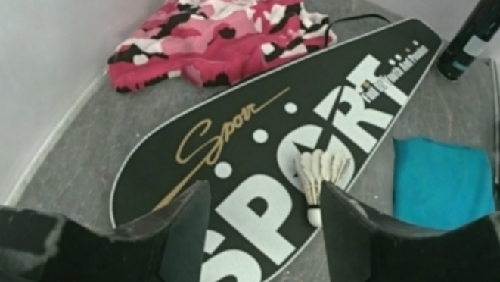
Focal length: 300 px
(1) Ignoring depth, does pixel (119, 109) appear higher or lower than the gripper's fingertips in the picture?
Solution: higher
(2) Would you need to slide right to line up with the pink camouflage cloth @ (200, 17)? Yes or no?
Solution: no
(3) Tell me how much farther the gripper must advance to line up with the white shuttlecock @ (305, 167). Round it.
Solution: approx. 11 centimeters
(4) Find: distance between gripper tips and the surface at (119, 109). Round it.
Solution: approx. 38 centimeters
